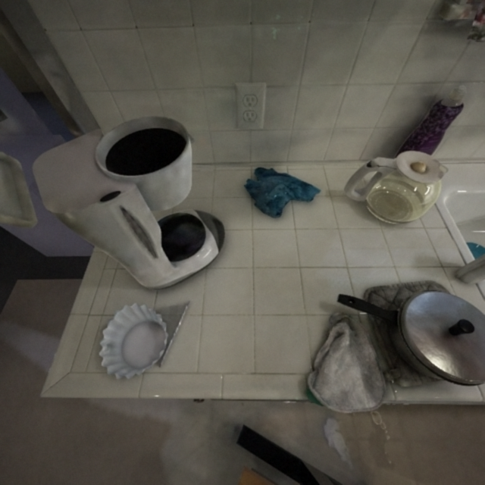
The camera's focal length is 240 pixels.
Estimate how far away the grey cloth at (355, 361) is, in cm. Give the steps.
Actual size ≈ 15.5 cm
Edges: (337, 412), (366, 331)
Size in pixels = sqrt((366 - 337)^2 + (412 - 331)^2) = 86 px
Depth = focal length * actual size / size in pixels = 240 * 15.5 / 86 = 43.3 cm
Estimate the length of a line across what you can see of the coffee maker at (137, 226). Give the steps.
Actual size ≈ 31.6 cm
Edges: (106, 134), (159, 290)
Size in pixels = sqrt((159 - 106)^2 + (290 - 134)^2) = 165 px
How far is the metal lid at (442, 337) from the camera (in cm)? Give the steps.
Actual size ≈ 15.2 cm
Edges: (442, 291), (442, 375)
Size in pixels = 375 - 291 = 84 px
Depth = focal length * actual size / size in pixels = 240 * 15.2 / 84 = 43.4 cm
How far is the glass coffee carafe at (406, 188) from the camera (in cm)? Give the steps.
Actual size ≈ 17.5 cm
Edges: (369, 161), (431, 206)
Size in pixels = sqrt((431 - 369)^2 + (206 - 161)^2) = 77 px
Depth = focal length * actual size / size in pixels = 240 * 17.5 / 77 = 54.5 cm
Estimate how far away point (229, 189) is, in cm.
72.0
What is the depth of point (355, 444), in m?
1.12
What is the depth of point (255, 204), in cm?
67.9
